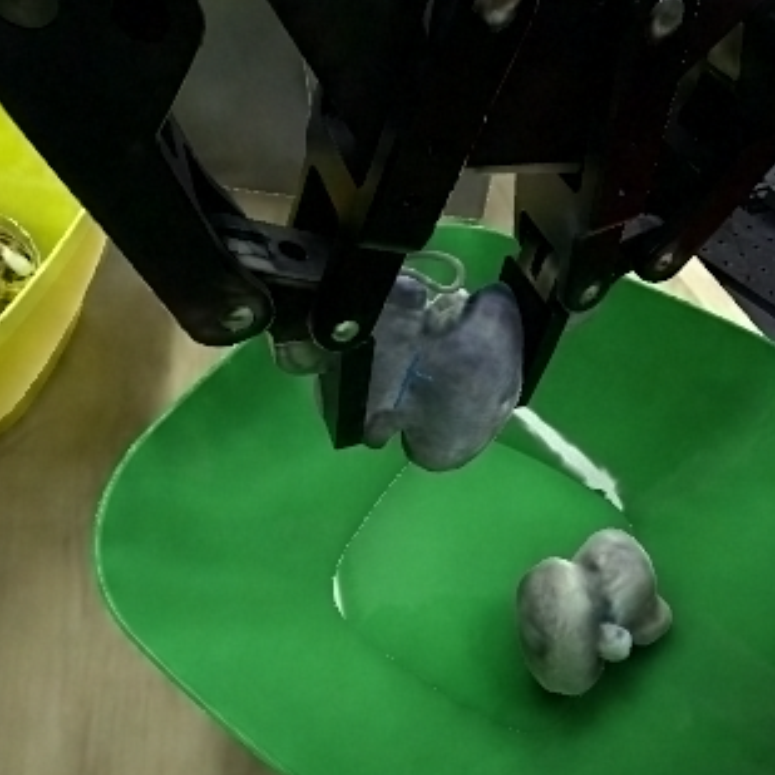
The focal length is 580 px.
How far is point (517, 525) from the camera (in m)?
0.24
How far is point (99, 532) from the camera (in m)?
0.15
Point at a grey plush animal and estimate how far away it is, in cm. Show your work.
Position in the image: (610, 620)
Endpoints: (521, 649), (654, 576)
Apparent span = √((654 − 521)² + (649 − 576)²) = 152 px
Actual span ≈ 5.2 cm
Distance = focal length × actual span ÷ apparent span = 580 × 5.2 ÷ 152 = 19.8 cm
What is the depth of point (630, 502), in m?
0.25
